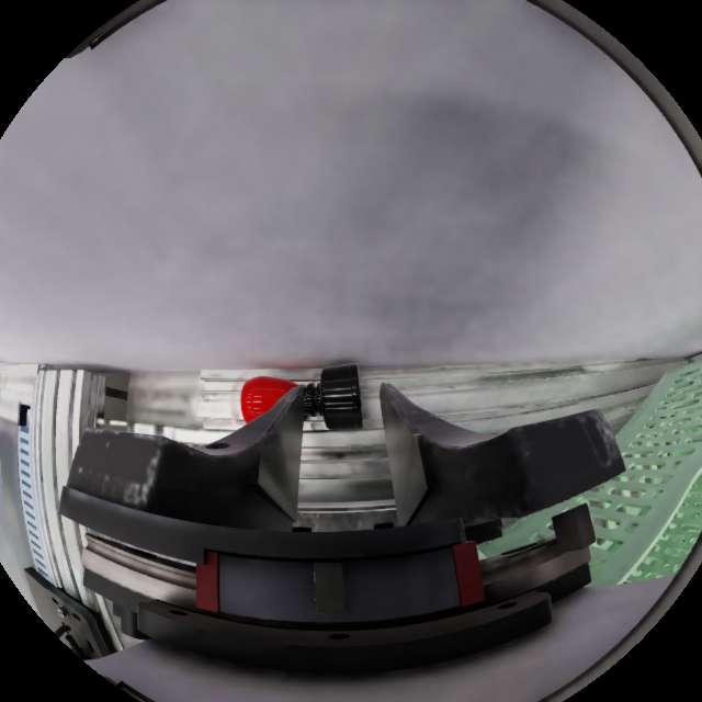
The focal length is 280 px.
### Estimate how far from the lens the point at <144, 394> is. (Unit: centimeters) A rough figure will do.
20

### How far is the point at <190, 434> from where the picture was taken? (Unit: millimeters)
159

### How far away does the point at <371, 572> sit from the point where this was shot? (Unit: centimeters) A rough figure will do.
2

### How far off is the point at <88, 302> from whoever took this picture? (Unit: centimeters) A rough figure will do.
7

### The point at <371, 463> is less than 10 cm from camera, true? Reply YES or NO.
NO

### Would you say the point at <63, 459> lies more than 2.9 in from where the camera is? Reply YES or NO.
YES

